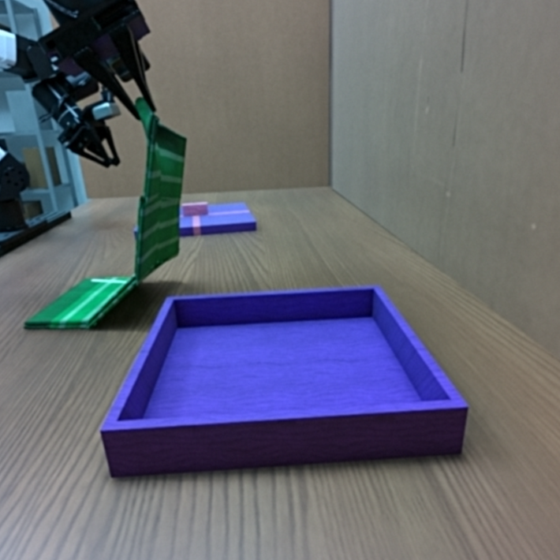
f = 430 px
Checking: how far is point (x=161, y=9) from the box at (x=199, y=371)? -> About 123 cm
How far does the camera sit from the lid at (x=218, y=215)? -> About 96 cm
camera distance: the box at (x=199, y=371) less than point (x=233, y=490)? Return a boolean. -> False
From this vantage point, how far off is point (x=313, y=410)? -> About 27 cm
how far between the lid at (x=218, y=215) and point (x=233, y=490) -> About 76 cm
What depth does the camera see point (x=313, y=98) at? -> About 135 cm
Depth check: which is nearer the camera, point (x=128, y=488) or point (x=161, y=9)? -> Point (x=128, y=488)
